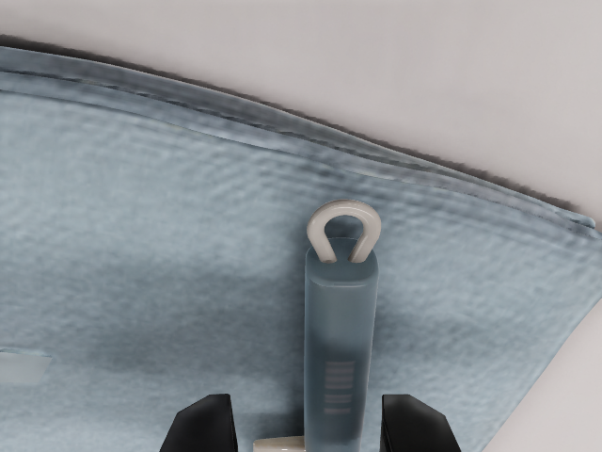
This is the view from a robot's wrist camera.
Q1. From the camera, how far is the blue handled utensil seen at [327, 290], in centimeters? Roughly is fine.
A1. 9 centimeters

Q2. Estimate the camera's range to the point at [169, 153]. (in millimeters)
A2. 100 millimeters

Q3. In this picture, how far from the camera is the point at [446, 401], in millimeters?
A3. 135 millimeters

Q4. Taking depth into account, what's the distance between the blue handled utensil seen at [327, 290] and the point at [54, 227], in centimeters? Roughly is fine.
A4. 5 centimeters

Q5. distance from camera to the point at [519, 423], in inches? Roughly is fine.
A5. 6 inches

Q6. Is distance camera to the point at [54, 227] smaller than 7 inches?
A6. yes

